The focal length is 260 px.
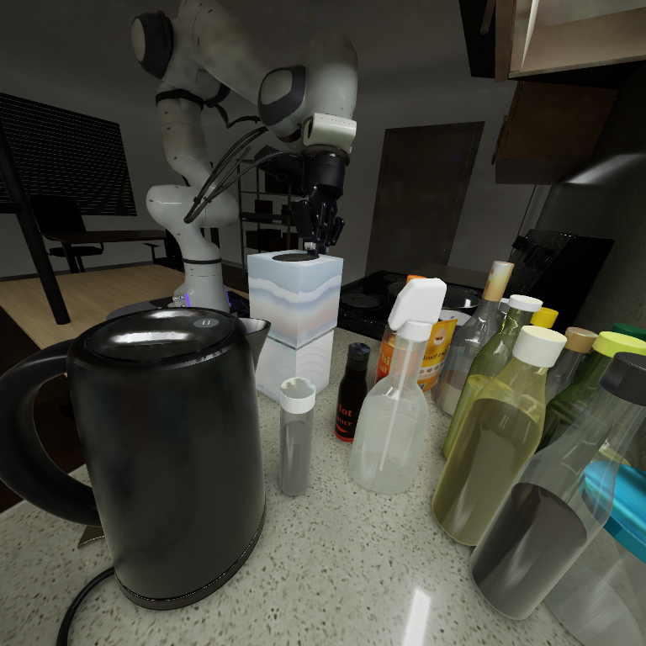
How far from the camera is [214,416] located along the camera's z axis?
0.191 meters

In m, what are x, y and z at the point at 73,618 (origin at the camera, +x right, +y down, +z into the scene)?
(-0.217, 0.257, 0.224)

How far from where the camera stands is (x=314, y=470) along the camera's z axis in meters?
0.368

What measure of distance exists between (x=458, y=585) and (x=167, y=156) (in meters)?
1.004

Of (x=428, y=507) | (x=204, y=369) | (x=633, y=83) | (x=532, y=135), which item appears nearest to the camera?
(x=204, y=369)

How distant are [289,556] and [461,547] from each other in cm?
19.5

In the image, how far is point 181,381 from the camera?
17.0 centimetres

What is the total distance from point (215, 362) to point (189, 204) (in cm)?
68.8

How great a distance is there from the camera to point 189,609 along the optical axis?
234 mm

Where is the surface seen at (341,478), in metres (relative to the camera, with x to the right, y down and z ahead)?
(0.026, 0.217, 0.360)

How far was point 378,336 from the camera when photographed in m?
0.760

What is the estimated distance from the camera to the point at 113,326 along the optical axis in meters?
0.199

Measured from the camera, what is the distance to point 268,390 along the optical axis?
19.52 inches

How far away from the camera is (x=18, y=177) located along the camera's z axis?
69.0 cm

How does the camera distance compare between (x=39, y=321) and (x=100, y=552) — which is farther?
(x=39, y=321)

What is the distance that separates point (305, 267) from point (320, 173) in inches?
6.73

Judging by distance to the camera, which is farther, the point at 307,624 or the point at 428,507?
the point at 428,507
